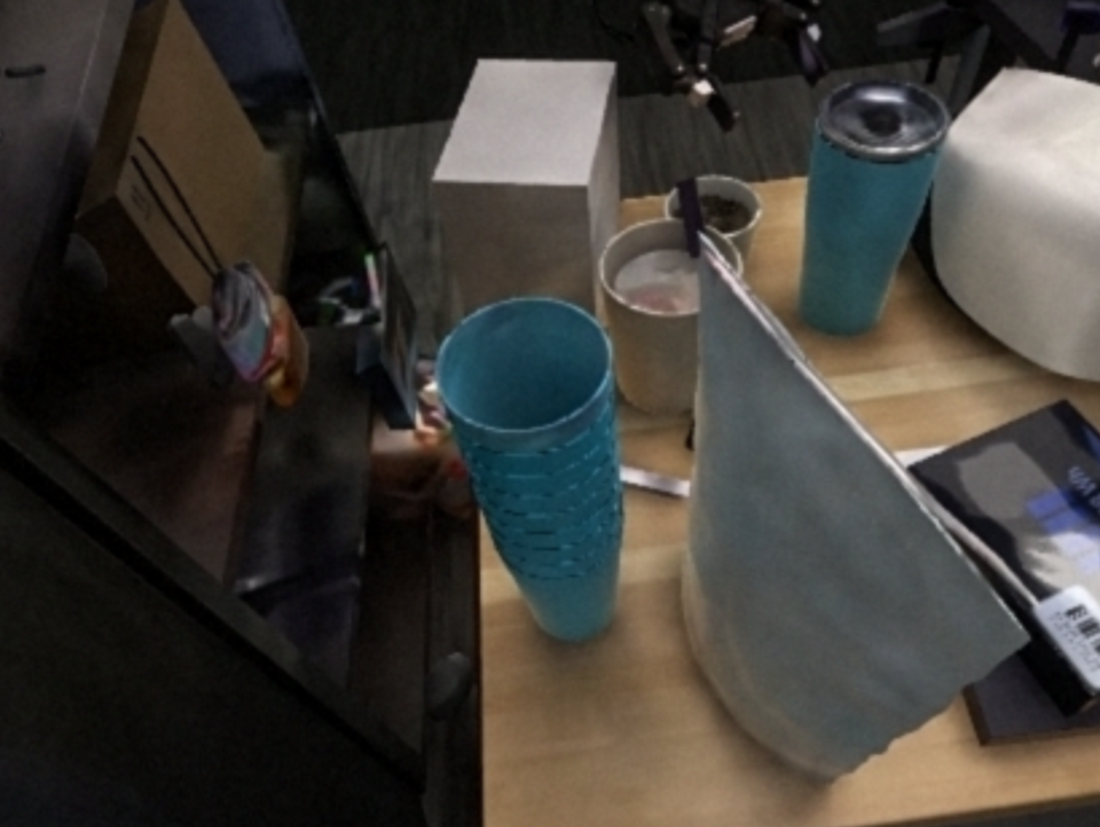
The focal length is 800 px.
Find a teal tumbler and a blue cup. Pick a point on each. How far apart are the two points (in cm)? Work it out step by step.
Teal tumbler: pixel (865, 226), depth ≈ 56.9 cm
Blue cup: pixel (537, 387), depth ≈ 41.6 cm
Offset across the image ≈ 25.6 cm
Depth offset = 56.9 - 41.6 = 15.3 cm
Distance = sqrt(offset across the image^2 + depth offset^2) = sqrt(25.6^2 + 15.3^2) = 29.8 cm
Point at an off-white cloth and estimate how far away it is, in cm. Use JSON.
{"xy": [1079, 234], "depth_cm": 53.9}
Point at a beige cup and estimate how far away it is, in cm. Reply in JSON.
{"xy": [655, 369], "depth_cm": 58.6}
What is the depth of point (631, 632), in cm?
54.4
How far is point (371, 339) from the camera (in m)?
1.334
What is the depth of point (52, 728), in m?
0.490
